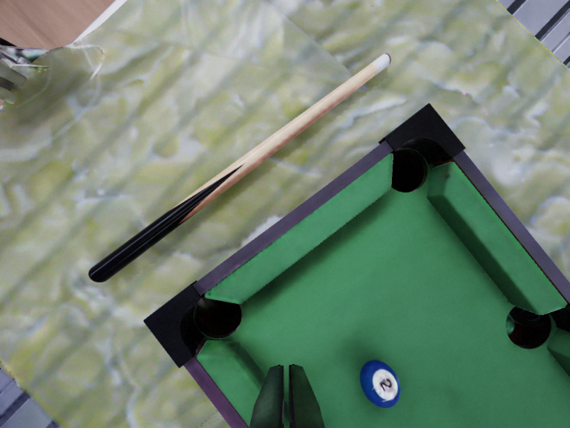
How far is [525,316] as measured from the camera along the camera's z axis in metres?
0.17

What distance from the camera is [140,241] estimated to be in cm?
18.6

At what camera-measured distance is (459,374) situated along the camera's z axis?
0.15 m

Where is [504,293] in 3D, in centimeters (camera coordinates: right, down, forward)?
(16.2, 5.9, 15.2)

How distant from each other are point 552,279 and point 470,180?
8.4 centimetres

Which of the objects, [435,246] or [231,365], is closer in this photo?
[231,365]

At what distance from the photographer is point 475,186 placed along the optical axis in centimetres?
13.7

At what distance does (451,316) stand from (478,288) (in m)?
0.03

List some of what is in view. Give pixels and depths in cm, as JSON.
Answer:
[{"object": "wooden cue stick", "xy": [332, 99], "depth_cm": 19.5}, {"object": "blue pool ball", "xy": [381, 380], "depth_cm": 12.9}]

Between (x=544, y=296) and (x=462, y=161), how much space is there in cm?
10.4

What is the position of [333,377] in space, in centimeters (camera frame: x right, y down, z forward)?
(3.6, 11.9, 15.0)

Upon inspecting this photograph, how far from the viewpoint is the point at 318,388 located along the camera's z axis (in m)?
0.15

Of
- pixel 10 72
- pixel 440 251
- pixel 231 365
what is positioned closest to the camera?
pixel 231 365

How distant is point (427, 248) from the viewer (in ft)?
0.50

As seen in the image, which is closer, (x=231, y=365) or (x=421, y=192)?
(x=231, y=365)

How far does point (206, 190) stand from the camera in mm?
189

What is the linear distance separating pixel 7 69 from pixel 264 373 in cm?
32.2

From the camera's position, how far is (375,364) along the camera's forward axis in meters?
0.14
